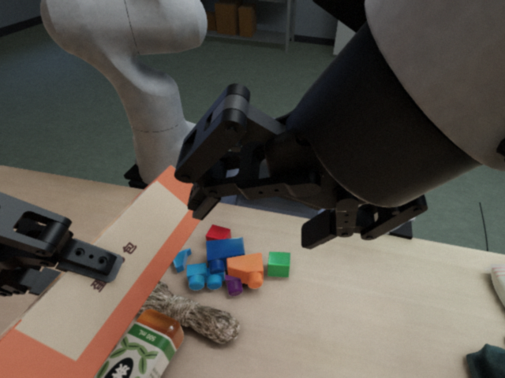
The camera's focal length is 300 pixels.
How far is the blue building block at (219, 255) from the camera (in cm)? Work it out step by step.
True size: about 6.5 cm
Edges: (206, 257), (244, 253)
Apparent size = sqrt((244 - 206)^2 + (257 - 253)^2) = 38 px
Depth = focal length * true size / apparent size = 300 * 6.5 / 38 = 51.3 cm
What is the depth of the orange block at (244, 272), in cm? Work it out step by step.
True size: about 5.1 cm
Edges: (243, 255), (246, 284)
Apparent size = sqrt((246 - 243)^2 + (284 - 255)^2) = 29 px
Depth = focal length * true size / apparent size = 300 * 5.1 / 29 = 52.8 cm
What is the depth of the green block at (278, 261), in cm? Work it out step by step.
True size: about 4.7 cm
Edges: (278, 277), (279, 252)
Apparent size = sqrt((279 - 278)^2 + (277 - 252)^2) = 25 px
Depth = focal length * true size / apparent size = 300 * 4.7 / 25 = 56.4 cm
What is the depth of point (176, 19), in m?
0.51
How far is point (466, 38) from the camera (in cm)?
7.6
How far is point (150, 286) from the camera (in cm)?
24.6
